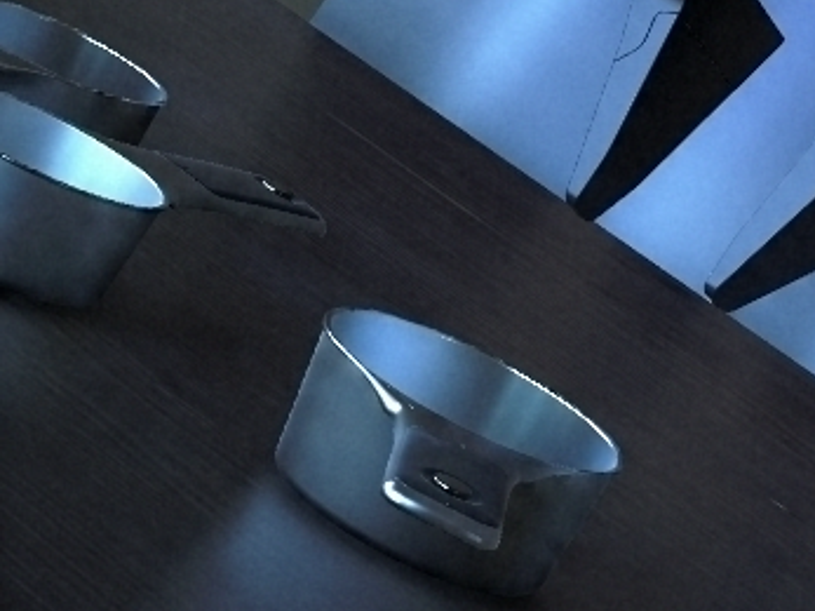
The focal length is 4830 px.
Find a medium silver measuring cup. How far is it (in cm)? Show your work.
Position in the image: (480, 478)
Endpoints: (300, 386), (579, 525)
Apparent size = √((579 − 300)² + (525 − 386)²) = 312 px
Real size ≈ 6.8 cm
Depth = focal length × real size / apparent size = 4830 × 6.8 / 312 = 105.3 cm
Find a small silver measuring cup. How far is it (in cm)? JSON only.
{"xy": [59, 193], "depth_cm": 107.5}
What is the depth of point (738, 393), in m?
1.361
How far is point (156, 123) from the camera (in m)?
1.321
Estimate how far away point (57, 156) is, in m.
1.133
